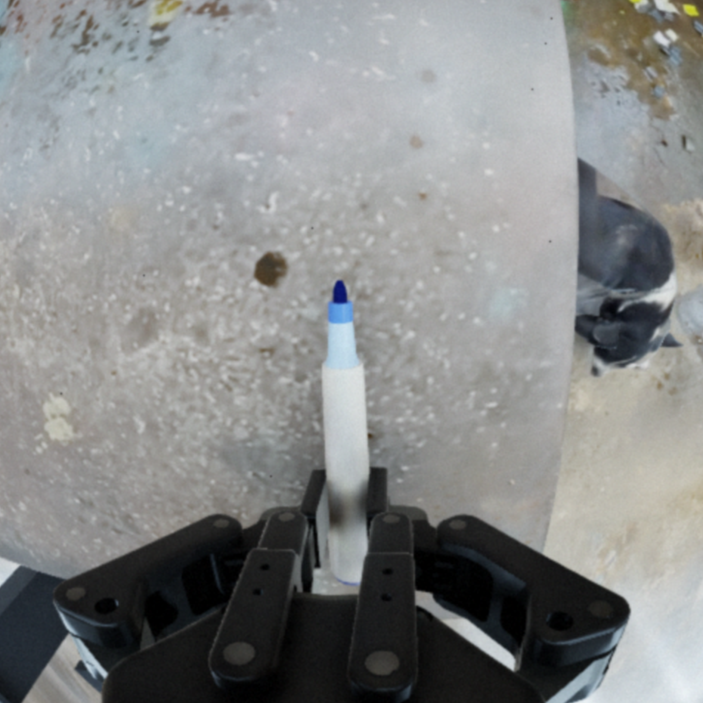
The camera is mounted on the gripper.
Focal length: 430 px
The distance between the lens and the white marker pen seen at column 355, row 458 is fourteen centimetres.
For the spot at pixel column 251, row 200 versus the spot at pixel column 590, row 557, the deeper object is the spot at pixel column 590, row 557.
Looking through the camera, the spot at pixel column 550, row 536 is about one hundred six centimetres away.
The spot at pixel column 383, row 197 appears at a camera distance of sixteen centimetres.
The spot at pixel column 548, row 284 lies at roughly sixteen centimetres from the camera.
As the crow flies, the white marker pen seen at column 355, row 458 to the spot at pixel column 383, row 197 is ten centimetres.
